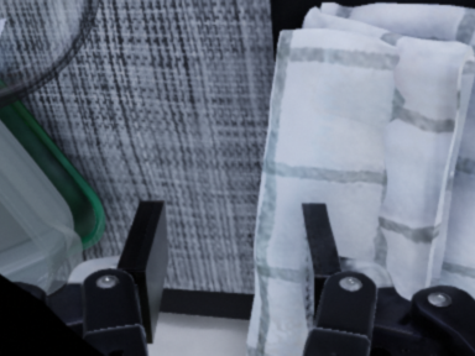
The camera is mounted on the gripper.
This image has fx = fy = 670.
Input: With 2.3 centimetres more along my pointing direction, would I still be short of the surface at (278, 349)?
(a) Yes
(b) No
Output: b
Input: how far left-right is the surface at (376, 104) relative to the hand
(a) 4 centimetres right
(b) 4 centimetres left
Output: a
Input: For alignment with the surface at (278, 349), how should the TCP move across and up or down in its own frame?
(a) 2 centimetres right, 6 centimetres down
(b) 2 centimetres right, 6 centimetres up
Output: a
